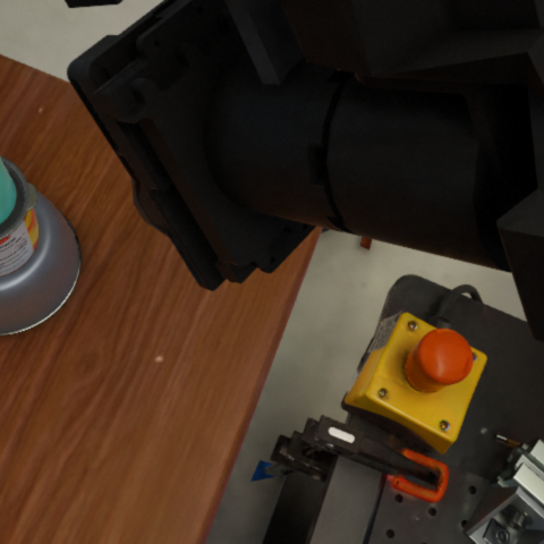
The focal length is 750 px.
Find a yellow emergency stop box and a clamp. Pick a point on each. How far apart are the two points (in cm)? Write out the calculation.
Yellow emergency stop box: pixel (405, 380), depth ≈ 52.3 cm
Clamp: pixel (428, 477), depth ≈ 53.1 cm
Offset in the image plane ≈ 7.3 cm
Depth offset = 53.1 - 52.3 = 0.8 cm
Total distance = sqrt(offset in the image plane^2 + depth offset^2) = sqrt(7.3^2 + 0.8^2) = 7.3 cm
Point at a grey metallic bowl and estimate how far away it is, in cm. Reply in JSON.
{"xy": [24, 297], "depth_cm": 51.2}
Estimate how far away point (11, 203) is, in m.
0.455
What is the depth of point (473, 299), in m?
0.620
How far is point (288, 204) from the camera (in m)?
0.230
